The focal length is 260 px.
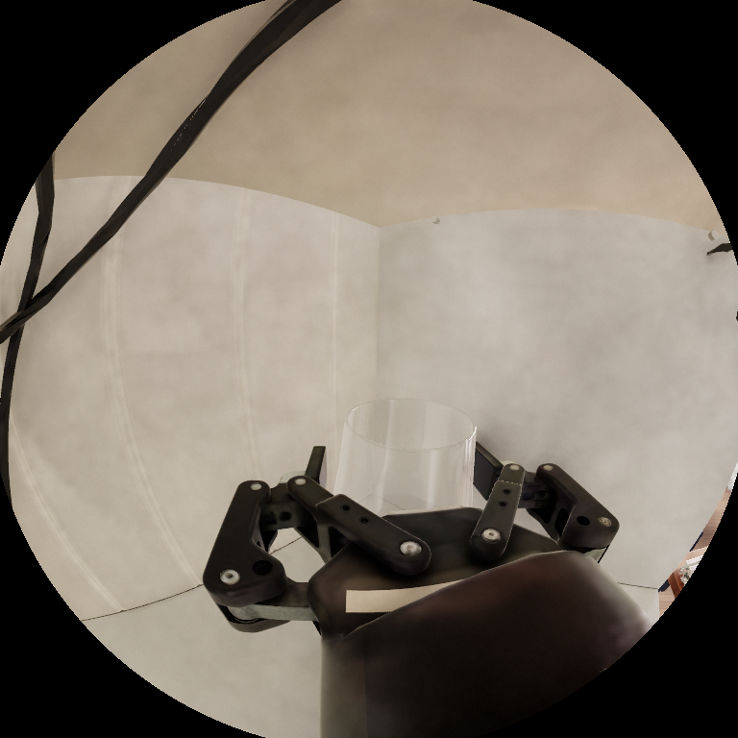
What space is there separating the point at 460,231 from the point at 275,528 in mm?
191

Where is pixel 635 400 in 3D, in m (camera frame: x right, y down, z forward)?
(0.144, 0.017, 0.090)

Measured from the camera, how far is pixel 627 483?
9.1cm

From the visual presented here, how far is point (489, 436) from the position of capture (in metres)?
0.15

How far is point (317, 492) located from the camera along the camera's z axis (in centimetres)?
9.4

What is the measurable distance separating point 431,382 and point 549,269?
10.6 centimetres

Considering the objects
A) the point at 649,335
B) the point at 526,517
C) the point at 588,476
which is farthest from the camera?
the point at 526,517

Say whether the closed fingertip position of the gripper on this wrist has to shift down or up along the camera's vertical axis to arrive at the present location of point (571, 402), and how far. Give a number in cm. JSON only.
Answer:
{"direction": "up", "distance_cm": 3.4}

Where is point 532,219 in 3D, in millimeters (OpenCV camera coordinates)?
(94, -86, 114)

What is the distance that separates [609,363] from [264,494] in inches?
7.00

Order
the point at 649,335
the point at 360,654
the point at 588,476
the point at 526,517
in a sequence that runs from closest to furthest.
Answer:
the point at 360,654 → the point at 649,335 → the point at 588,476 → the point at 526,517

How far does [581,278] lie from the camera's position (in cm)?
10.4

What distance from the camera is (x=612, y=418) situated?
3.94 inches

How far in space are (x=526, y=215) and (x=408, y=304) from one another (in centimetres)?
10.0

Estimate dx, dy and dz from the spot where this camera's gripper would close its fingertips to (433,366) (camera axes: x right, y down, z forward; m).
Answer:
(0.028, -0.054, 0.011)

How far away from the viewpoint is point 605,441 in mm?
103

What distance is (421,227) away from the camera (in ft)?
0.54

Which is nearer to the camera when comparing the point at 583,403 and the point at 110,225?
the point at 110,225

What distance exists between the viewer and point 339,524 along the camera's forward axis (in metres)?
0.07

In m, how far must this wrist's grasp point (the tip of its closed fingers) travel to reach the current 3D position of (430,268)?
0.12

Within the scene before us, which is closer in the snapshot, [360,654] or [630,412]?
[360,654]

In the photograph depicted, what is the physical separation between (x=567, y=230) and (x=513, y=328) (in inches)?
2.67

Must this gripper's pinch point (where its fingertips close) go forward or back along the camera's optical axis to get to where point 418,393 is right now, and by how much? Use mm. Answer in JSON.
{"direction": "forward", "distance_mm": 23}

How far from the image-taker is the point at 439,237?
15.6 cm

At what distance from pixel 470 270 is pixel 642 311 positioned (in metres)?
0.11

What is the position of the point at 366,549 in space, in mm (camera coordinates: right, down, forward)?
(-1, 53, 65)

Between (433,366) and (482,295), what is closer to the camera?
(482,295)
